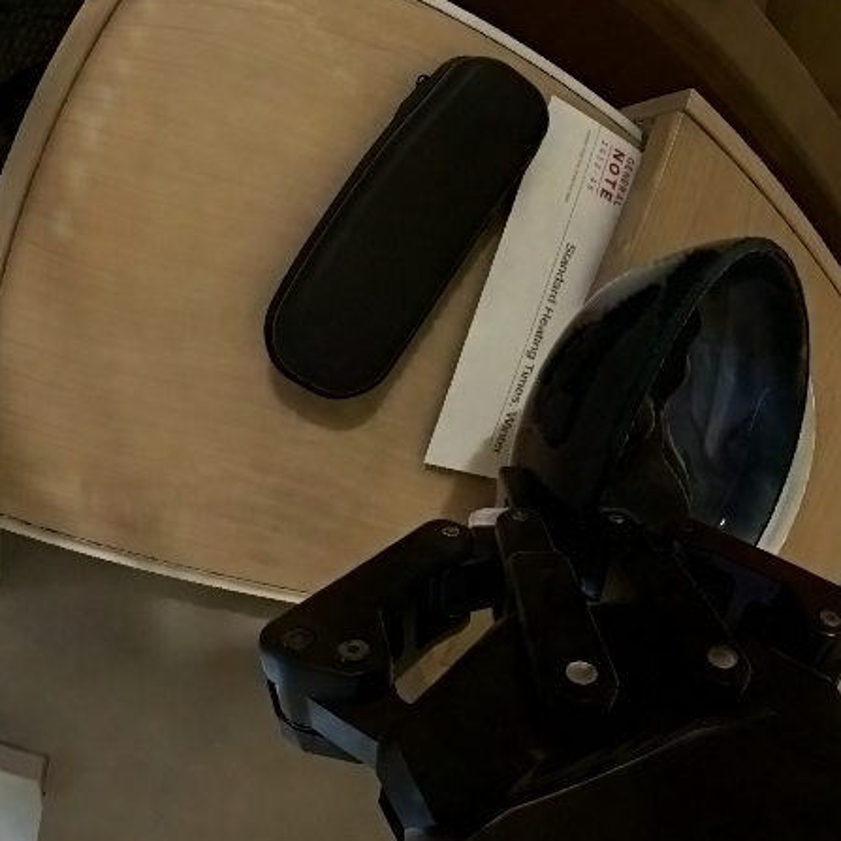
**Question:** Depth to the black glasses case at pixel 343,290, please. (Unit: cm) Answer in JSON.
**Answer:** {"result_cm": 20}

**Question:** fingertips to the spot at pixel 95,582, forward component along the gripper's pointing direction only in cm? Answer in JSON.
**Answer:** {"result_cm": 15}

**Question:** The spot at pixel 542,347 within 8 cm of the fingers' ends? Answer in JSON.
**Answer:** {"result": false}

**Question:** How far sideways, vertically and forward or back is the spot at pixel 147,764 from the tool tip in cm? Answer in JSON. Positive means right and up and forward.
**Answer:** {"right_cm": -22, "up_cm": -20, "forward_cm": 1}

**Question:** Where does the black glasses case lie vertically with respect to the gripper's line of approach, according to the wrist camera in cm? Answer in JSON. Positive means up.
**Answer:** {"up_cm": 6}

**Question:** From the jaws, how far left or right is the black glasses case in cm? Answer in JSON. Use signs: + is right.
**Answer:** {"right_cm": -7}

